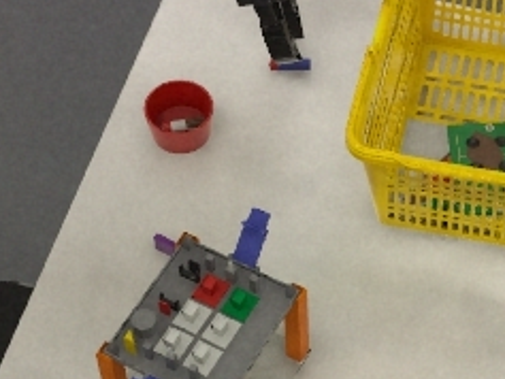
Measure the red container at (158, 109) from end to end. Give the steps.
Actual size ≈ 8.7 cm
Endpoints: (177, 80), (177, 152)
Size in pixels = 152 - 80 = 72 px
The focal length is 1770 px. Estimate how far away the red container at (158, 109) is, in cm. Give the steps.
Depth = focal length * actual size / size in pixels = 1770 * 8.7 / 72 = 213.9 cm
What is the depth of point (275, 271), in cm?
197.6
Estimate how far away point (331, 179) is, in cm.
204.8
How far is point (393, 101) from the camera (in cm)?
202.3
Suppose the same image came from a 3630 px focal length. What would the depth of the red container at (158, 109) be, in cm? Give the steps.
Depth = focal length * actual size / size in pixels = 3630 * 8.7 / 72 = 438.6 cm
